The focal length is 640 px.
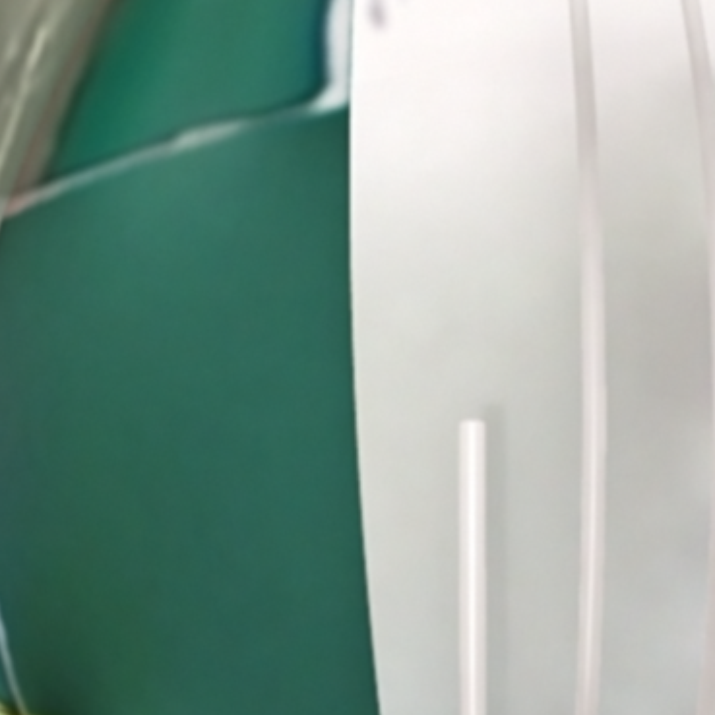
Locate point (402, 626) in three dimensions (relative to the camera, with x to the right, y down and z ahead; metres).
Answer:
(0.009, 0.059, 0.132)

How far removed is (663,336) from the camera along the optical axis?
118 mm

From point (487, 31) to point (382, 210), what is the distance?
0.175 ft

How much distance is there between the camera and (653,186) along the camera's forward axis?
0.12 metres

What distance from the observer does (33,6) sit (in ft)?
0.64

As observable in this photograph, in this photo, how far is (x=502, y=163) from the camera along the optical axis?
0.14m

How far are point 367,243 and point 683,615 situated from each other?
4.22 inches

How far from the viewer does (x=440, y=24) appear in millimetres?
150

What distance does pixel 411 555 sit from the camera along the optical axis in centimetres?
13.3

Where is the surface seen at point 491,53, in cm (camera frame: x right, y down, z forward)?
(2.9, -7.5, 14.3)

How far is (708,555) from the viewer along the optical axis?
108 mm

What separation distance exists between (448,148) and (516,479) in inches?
3.03

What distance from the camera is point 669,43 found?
126mm

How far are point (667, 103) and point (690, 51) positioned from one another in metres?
0.01

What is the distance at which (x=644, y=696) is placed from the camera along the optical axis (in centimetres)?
10.8

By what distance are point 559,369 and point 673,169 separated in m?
0.05

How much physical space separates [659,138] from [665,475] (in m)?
0.07

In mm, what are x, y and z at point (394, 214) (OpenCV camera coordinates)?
(8, -33, 146)
